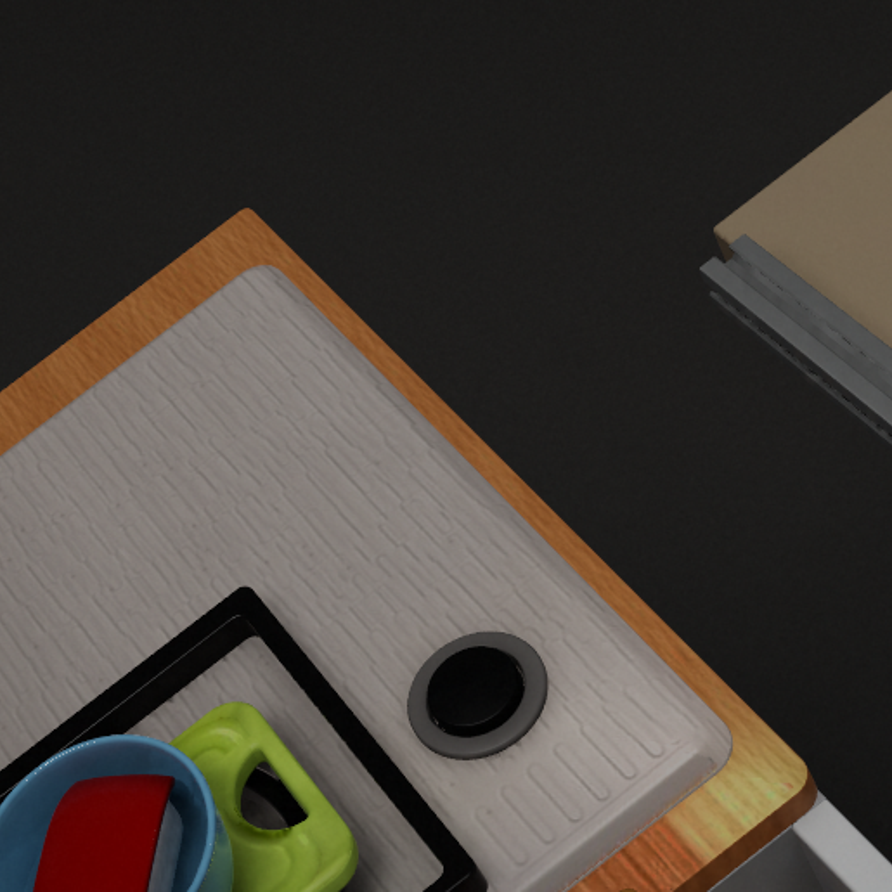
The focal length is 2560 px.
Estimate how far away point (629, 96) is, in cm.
200.8
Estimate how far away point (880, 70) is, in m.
1.913
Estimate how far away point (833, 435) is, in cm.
172.4
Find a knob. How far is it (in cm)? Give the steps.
Position in the image: (465, 685)
Opposite edges: (426, 747), (529, 644)
Size in the image = sqrt((529 - 426)^2 + (747 - 644)^2) = 146 px
Real size ≈ 4.4 cm
Depth = focal length * real size / size in the image = 2560 * 4.4 / 146 = 77.2 cm
